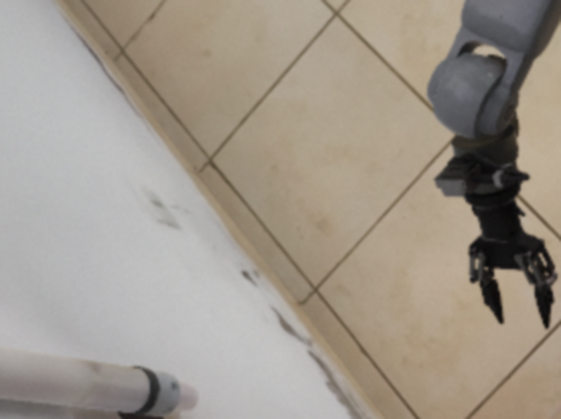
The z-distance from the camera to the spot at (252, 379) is 2.3 m.
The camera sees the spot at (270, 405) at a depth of 2.2 m.
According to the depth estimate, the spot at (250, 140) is 3.0 m from the camera.
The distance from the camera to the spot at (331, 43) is 2.9 m.
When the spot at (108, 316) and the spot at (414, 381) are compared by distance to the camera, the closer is the spot at (108, 316).
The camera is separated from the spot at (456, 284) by 2.6 m.
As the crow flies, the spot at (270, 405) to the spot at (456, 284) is 0.6 m.
